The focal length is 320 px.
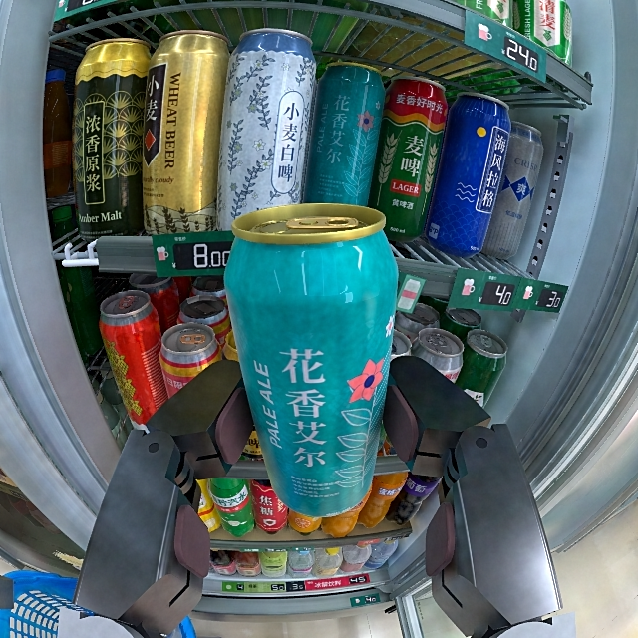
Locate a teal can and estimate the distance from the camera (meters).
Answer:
(309, 356), 0.099 meters

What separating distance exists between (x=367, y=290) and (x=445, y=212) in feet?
0.769

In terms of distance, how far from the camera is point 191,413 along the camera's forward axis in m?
0.120

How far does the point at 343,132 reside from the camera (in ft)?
0.803

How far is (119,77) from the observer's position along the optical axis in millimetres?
145

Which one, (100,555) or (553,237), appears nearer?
(100,555)

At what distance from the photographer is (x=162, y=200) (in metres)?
0.201

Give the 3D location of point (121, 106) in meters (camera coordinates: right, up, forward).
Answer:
(-0.141, 0.151, 0.159)

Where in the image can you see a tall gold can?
(170, 123)

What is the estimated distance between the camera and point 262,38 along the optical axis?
0.499ft

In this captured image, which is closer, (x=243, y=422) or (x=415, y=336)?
(x=243, y=422)

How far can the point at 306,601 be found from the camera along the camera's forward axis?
605 mm

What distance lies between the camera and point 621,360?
0.665 ft

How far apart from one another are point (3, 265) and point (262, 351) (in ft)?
0.721

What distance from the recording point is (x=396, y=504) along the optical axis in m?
0.521

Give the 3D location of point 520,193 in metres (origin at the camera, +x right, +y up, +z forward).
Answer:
(0.220, 0.137, 0.280)

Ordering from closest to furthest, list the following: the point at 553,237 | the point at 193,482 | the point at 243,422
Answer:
the point at 193,482 < the point at 243,422 < the point at 553,237

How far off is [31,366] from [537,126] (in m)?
0.584

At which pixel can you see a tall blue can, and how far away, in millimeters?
(451, 225), 280 millimeters

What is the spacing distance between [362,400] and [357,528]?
0.579 m
